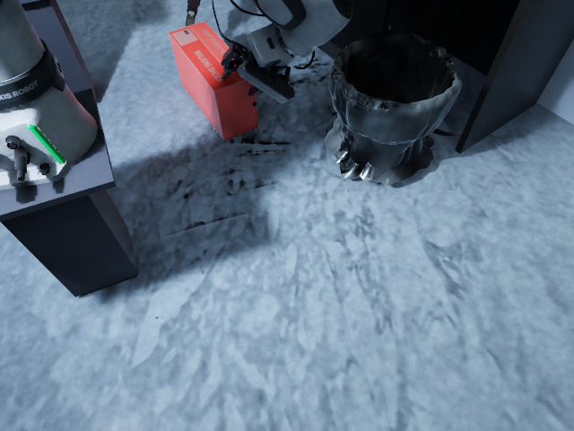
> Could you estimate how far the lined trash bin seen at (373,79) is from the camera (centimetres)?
104.7 cm
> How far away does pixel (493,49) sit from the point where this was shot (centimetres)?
121.6 cm
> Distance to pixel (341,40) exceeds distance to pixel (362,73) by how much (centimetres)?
20.9 cm
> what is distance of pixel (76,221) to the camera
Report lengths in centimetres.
69.7 cm
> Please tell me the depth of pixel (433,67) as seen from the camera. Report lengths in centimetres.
95.6 cm
